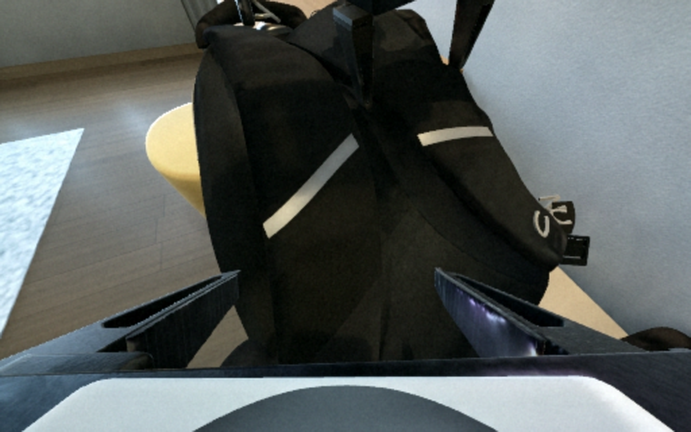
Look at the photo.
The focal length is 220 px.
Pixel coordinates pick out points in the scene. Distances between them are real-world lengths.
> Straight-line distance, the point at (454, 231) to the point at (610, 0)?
29 cm
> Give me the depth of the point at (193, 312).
7 cm
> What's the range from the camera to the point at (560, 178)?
32 cm
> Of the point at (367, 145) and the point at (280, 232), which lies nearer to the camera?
The point at (280, 232)
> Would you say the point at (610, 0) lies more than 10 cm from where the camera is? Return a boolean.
True
